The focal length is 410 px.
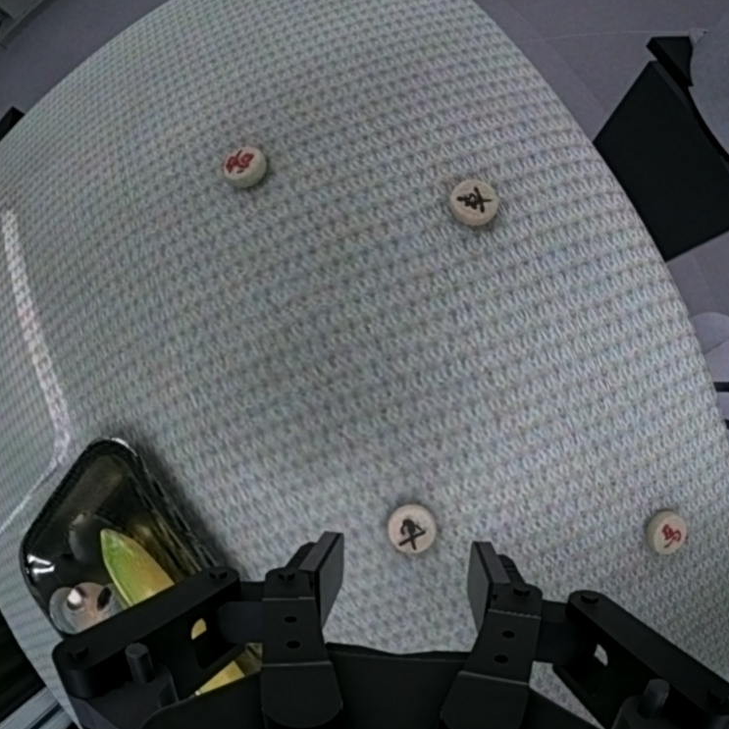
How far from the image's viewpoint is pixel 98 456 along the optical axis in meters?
0.21

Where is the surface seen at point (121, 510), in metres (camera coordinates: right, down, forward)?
(-0.161, 0.088, 0.224)

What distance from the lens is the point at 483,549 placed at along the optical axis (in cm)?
12.5

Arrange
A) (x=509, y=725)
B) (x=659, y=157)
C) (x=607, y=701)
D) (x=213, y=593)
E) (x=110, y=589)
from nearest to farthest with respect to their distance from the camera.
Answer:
1. (x=509, y=725)
2. (x=607, y=701)
3. (x=213, y=593)
4. (x=110, y=589)
5. (x=659, y=157)

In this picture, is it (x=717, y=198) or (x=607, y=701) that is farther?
(x=717, y=198)

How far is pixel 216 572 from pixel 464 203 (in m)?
0.19

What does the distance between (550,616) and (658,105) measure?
1.141ft

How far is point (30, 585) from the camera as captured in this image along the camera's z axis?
0.22m

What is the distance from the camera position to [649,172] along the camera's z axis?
0.27 meters

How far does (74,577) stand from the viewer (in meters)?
0.23

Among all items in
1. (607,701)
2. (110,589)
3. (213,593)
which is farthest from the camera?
(110,589)

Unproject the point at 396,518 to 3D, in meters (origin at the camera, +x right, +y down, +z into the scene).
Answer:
(0.015, 0.075, 0.191)

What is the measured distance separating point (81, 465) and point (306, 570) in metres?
0.19

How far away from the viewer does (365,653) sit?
6.9cm

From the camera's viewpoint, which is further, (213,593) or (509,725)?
(213,593)

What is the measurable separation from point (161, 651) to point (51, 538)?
0.25 meters

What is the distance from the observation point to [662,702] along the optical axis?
4.3cm

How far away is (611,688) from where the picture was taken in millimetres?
59

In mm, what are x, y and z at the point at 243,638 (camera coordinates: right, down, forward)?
(-35, 73, 92)

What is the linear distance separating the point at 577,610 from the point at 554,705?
37mm

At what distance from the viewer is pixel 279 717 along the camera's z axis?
0.133 feet

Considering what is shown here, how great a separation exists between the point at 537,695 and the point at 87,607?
270 mm

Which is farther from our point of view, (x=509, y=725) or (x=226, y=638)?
(x=226, y=638)
